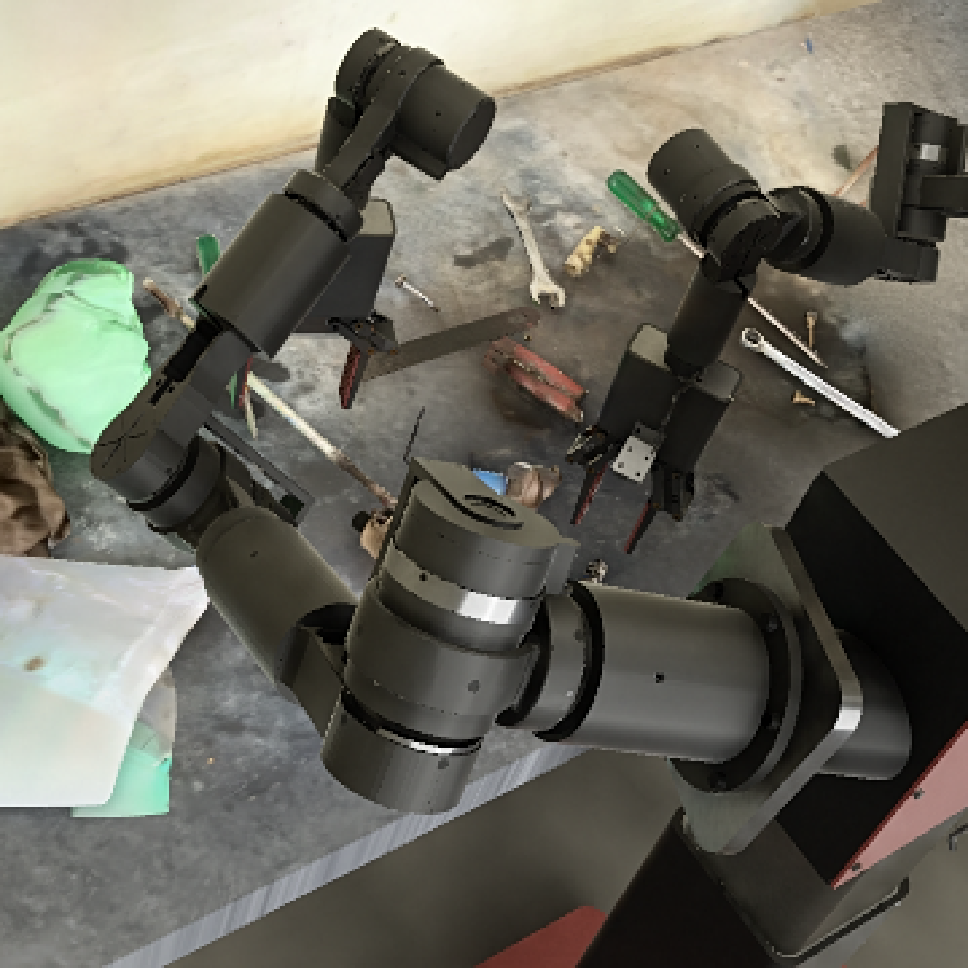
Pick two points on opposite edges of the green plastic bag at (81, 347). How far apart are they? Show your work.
Actual span ~ 14.9 cm
Edge pixels: (21, 418), (131, 291)
Span in pixels = sqrt((131 - 21)**2 + (418 - 291)**2) = 168 px
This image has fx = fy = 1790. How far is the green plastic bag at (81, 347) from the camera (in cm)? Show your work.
Depth = focal length * actual span / span in pixels = 1790 * 14.9 / 168 = 158.8 cm
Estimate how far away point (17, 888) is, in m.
1.360
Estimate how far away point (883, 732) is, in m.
1.081
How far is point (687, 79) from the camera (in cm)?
221.9
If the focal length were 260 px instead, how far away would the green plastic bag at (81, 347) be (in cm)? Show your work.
Depth = focal length * actual span / span in pixels = 260 * 14.9 / 168 = 23.1 cm
